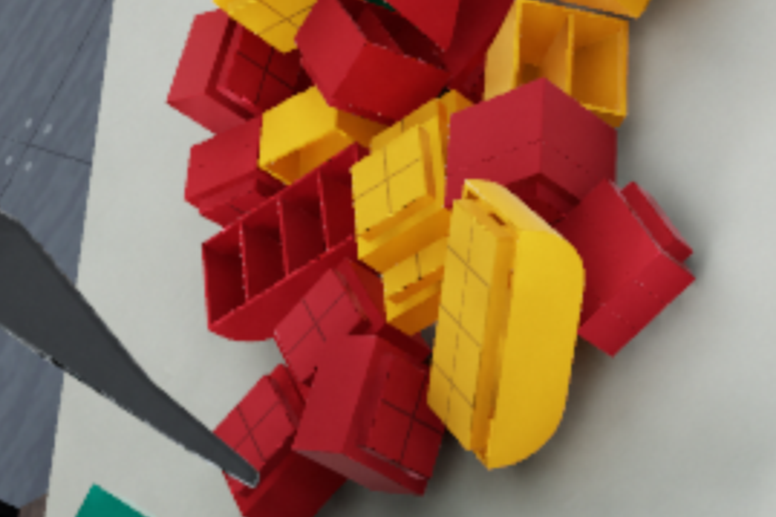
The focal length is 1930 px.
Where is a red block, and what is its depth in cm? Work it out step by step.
Position in the image: (610, 218)
Opposite edges: (568, 215), (660, 313)
Apparent size = sqrt((660 - 568)**2 + (313 - 215)**2) = 134 px
Physical size ~ 3.5 cm
Distance from the camera = focal length * physical size / apparent size = 1930 * 3.5 / 134 = 50.4 cm
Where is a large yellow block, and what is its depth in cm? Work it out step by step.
Position in the image: (517, 388)
Opposite edges: (488, 467), (523, 202)
Apparent size = sqrt((523 - 488)**2 + (467 - 202)**2) = 267 px
Physical size ~ 6.6 cm
Distance from the camera = focal length * physical size / apparent size = 1930 * 6.6 / 267 = 47.7 cm
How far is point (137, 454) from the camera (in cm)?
59.9
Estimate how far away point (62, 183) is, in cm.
228.2
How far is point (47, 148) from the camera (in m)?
2.346
